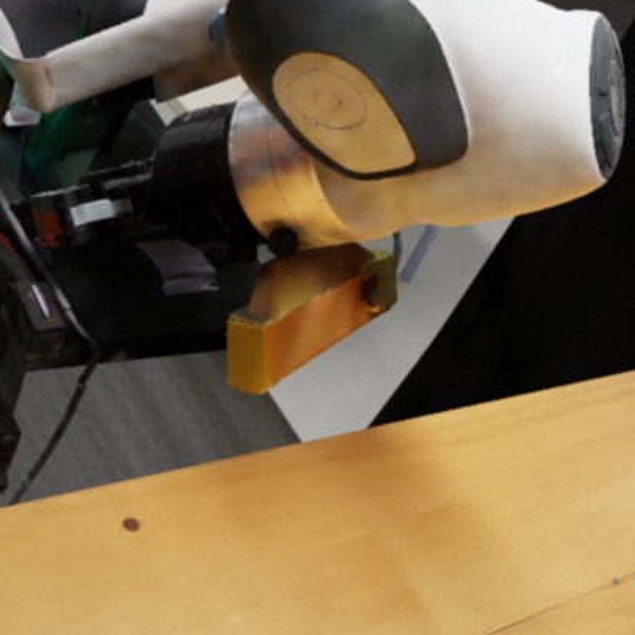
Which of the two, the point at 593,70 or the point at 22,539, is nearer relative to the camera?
the point at 593,70

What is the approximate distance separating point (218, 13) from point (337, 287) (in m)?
0.156

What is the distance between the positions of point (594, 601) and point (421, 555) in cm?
10.9

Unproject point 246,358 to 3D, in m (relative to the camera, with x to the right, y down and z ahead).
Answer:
(-0.034, 0.020, 0.533)

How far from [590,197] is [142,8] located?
2.075ft

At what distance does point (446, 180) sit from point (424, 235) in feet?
6.131

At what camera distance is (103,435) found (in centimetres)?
174.2

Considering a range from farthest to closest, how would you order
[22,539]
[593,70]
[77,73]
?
[77,73], [22,539], [593,70]

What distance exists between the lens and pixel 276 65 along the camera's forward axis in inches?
16.18

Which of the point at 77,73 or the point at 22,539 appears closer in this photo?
the point at 22,539

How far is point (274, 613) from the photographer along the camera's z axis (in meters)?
0.522

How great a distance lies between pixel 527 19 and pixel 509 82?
2.5 centimetres

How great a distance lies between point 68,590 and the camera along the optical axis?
0.491 m

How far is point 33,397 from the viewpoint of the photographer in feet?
5.731

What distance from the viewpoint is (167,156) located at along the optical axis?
1.803 feet

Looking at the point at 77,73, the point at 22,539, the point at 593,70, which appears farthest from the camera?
the point at 77,73

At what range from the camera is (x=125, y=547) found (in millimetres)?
519

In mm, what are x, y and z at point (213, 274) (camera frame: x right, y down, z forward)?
(-67, -27, 718)

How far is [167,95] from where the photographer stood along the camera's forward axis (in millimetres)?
617

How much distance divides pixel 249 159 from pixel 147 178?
0.068 meters

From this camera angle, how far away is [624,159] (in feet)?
3.462

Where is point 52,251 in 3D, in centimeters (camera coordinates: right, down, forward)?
(-16.0, -4.0, 68.2)
